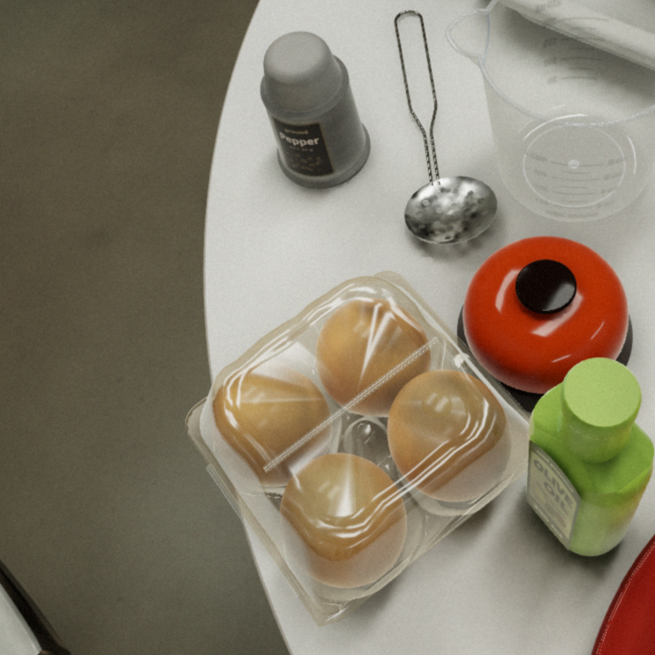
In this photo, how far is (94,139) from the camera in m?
1.456

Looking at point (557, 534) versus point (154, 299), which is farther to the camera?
point (154, 299)

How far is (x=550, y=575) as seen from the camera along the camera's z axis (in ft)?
1.153

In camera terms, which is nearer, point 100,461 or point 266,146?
point 266,146

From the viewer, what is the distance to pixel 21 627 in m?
0.687

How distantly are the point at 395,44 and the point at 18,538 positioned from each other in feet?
3.025

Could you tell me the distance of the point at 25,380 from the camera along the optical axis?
1.290 meters

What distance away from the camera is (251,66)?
487mm

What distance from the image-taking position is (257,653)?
108.1cm

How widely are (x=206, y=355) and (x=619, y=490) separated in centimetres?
101.0

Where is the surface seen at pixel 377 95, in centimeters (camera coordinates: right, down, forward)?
(2.5, -11.5, 46.4)

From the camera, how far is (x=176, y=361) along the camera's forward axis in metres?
1.261

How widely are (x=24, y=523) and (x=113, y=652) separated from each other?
206 mm

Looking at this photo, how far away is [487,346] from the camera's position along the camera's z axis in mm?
362

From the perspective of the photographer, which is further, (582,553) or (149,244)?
(149,244)

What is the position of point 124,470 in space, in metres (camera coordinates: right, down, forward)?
(-0.255, 0.179, 1.207)

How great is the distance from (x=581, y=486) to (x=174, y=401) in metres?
0.993
